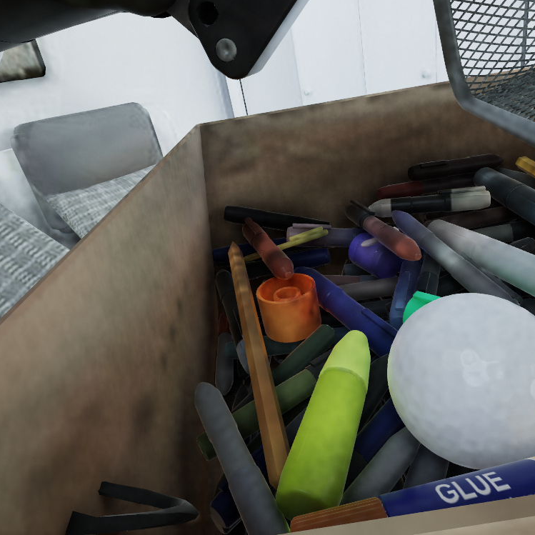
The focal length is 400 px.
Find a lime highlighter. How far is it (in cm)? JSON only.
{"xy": [345, 384], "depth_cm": 11.3}
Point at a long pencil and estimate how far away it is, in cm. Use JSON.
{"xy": [270, 428], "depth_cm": 11.2}
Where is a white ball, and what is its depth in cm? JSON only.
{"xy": [491, 351], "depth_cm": 8.5}
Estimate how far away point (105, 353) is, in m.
0.08
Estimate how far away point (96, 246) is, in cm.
8.8
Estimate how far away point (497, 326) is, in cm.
8.8
